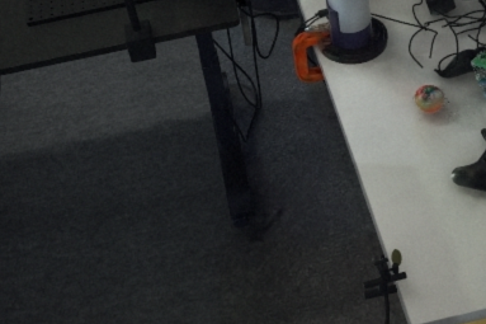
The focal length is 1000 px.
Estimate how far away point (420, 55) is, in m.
2.215
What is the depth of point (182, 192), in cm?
298.6
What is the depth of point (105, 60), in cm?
343.7
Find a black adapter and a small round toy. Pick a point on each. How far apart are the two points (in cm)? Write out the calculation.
Black adapter: at (444, 3), depth ≈ 227.5 cm
Small round toy: at (433, 107), depth ≈ 205.3 cm
Offset across the image ≈ 24.6 cm
Depth offset = 227.5 - 205.3 = 22.2 cm
Distance = √(offset across the image² + depth offset²) = √(24.6² + 22.2²) = 33.1 cm
